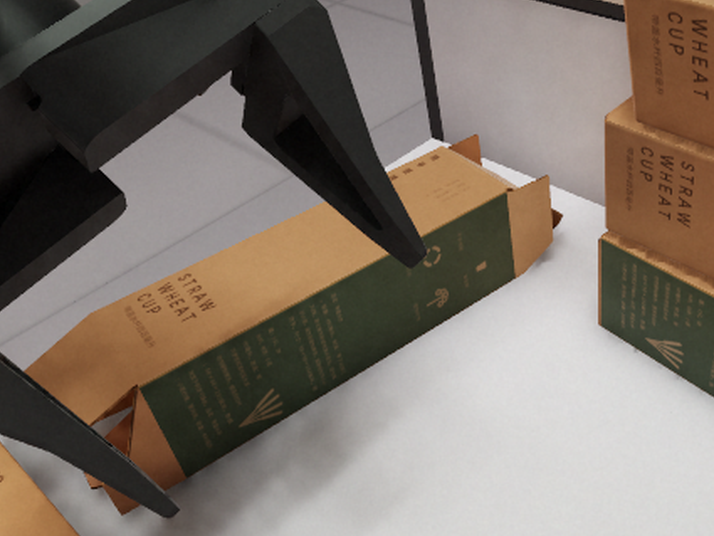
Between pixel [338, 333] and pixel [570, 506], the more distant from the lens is pixel [338, 333].
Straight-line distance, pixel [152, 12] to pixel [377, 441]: 23.9 centimetres.
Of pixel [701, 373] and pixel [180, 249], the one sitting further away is pixel [180, 249].
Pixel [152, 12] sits 20.7 centimetres from the camera.
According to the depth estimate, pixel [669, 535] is 31.5 centimetres from the camera.
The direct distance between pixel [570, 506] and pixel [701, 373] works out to 9.0 centimetres.
